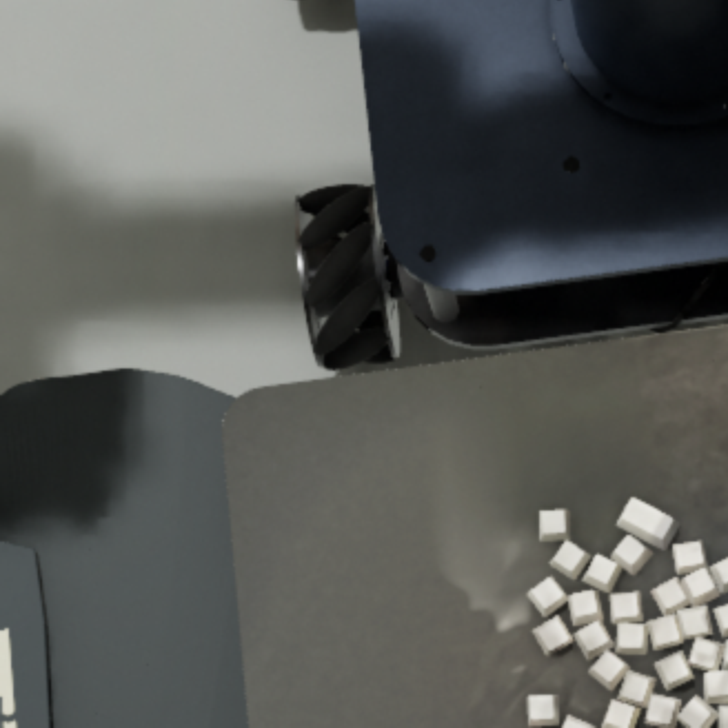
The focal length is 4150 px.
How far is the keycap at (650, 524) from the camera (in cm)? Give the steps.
Physical span ≈ 3.4 cm
Edges: (623, 511), (674, 536)
Span in the image = sqrt((674 - 623)^2 + (536 - 511)^2) = 57 px
Distance from the camera = focal length * physical span / span in the image = 4150 * 3.4 / 57 = 247.5 cm
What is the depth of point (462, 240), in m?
3.02
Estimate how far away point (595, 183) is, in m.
3.04
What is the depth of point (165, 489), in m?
2.52
